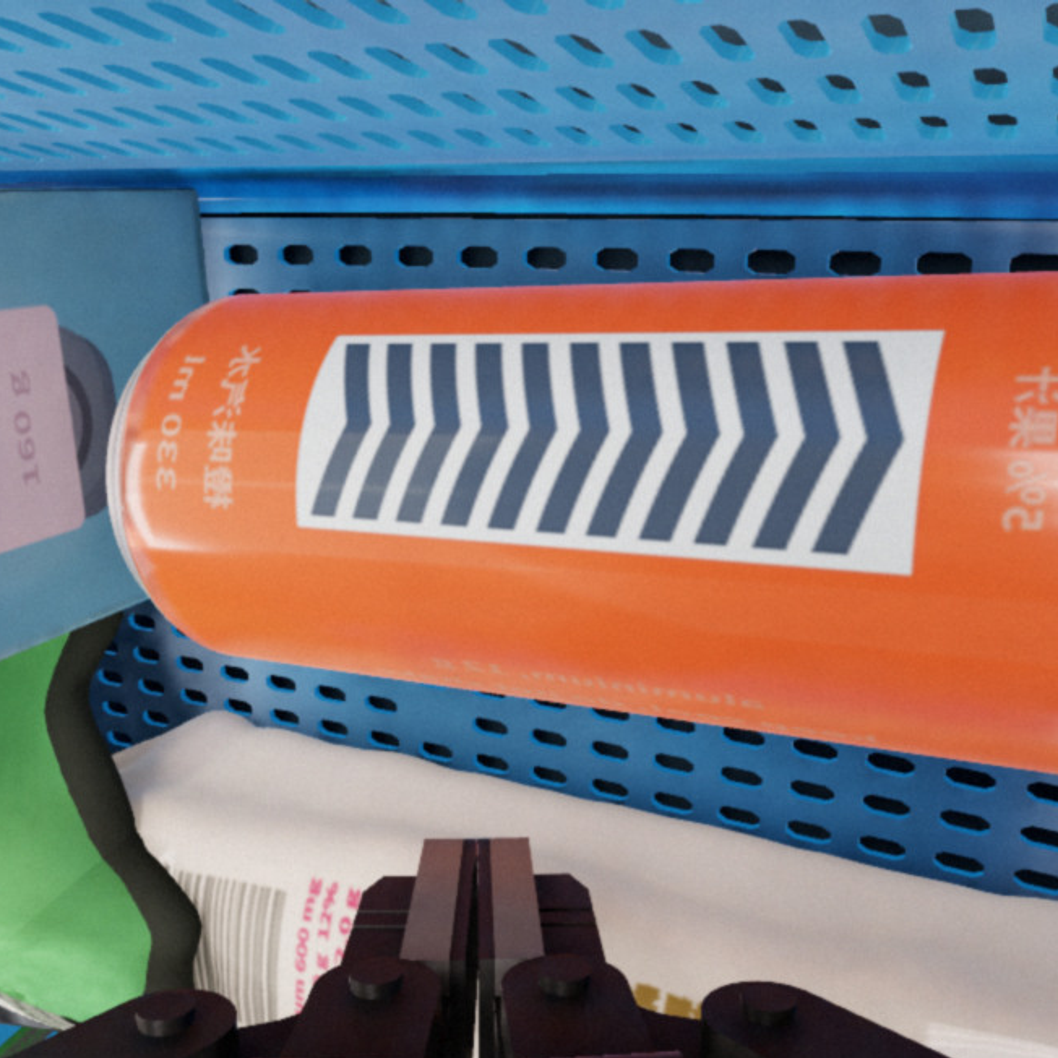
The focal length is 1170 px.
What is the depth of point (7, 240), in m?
0.18
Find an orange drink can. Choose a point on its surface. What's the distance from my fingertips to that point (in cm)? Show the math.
Where the fingertips would meet: at (477, 930), depth ≈ 14.9 cm
Orange drink can: at (390, 485), depth ≈ 14.3 cm
Forward = object depth - fingertip depth = 14.3 - 14.9 = -0.6 cm
Right of the fingertips ≈ -1.0 cm
Down from the fingertips ≈ -5.6 cm
Total distance = sqrt(forward^2 + right^2 + down^2) = sqrt((-0.6)^2 + (-1.0)^2 + (-5.6)^2) = 5.7 cm
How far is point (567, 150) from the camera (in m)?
0.17
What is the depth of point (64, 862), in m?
0.20
